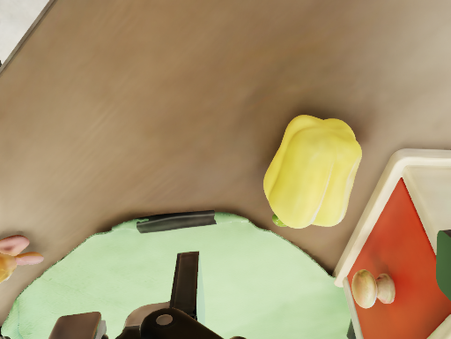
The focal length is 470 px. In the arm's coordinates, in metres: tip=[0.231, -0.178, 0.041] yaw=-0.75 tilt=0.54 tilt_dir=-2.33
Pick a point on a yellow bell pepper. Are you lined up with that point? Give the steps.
Yellow bell pepper: pixel (302, 188)
Going straight down, the gripper lands at: (275, 80)
Error right in the picture: about 0.010 m
Error up in the picture: about -0.041 m
Picture right, in the arm's axes = (cos(yaw), sin(yaw)) = (cos(-0.75), sin(-0.75)) = (0.732, -0.682)
Picture up, in the arm's axes = (-sin(yaw), cos(yaw)) = (0.682, 0.732)
Move = error right * picture right + error up * picture up = 0.010 * (0.732, -0.682) + (-0.041) * (0.682, 0.732) = (-0.021, -0.037) m
New position = tip + move = (0.231, -0.178) + (-0.021, -0.037) = (0.210, -0.215) m
Length of the move = sqrt((-0.021)^2 + (-0.037)^2) = 0.043 m
Lined up (within 0.02 m)? 0.043 >= 0.02, so no
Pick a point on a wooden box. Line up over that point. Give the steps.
Wooden box: pixel (432, 185)
Going straight down, the gripper lands at: (275, 80)
Error right in the picture: about 0.088 m
Error up in the picture: about -0.063 m
Picture right, in the arm's axes = (cos(yaw), sin(yaw)) = (cos(-0.75), sin(-0.75)) = (0.732, -0.682)
Picture up, in the arm's axes = (-sin(yaw), cos(yaw)) = (0.682, 0.732)
Move = error right * picture right + error up * picture up = 0.088 * (0.732, -0.682) + (-0.063) * (0.682, 0.732) = (0.021, -0.106) m
New position = tip + move = (0.231, -0.178) + (0.021, -0.106) = (0.252, -0.284) m
Length of the move = sqrt(0.021^2 + (-0.106)^2) = 0.108 m
Already lined up (within 0.02 m)? 0.108 >= 0.02, so no
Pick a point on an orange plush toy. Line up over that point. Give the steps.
Orange plush toy: pixel (11, 245)
Going straight down, the gripper lands at: (275, 80)
Error right in the picture: about -0.177 m
Error up in the picture: about -0.115 m
Picture right, in the arm's axes = (cos(yaw), sin(yaw)) = (cos(-0.75), sin(-0.75)) = (0.732, -0.682)
Picture up, in the arm's axes = (-sin(yaw), cos(yaw)) = (0.682, 0.732)
Move = error right * picture right + error up * picture up = -0.177 * (0.732, -0.682) + (-0.115) * (0.682, 0.732) = (-0.208, 0.037) m
New position = tip + move = (0.231, -0.178) + (-0.208, 0.037) = (0.023, -0.141) m
Length of the move = sqrt((-0.208)^2 + 0.037^2) = 0.211 m
Already lined up (within 0.02 m)? 0.211 >= 0.02, so no
